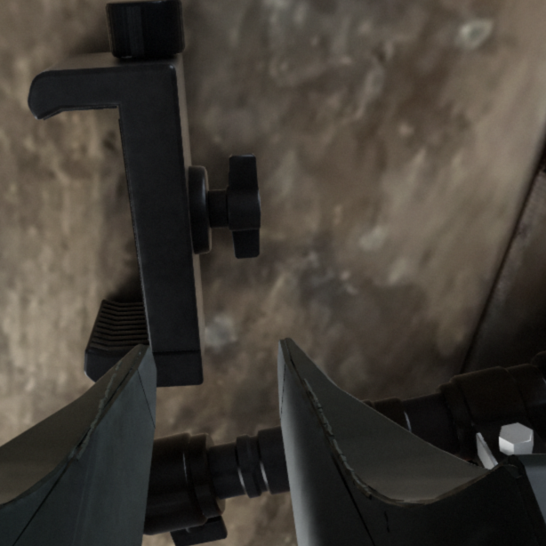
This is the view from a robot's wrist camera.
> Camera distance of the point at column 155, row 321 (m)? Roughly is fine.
0.16m
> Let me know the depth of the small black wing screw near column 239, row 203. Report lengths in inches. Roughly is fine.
6in
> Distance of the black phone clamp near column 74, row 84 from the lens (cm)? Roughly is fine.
14cm
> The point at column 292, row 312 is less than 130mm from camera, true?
no
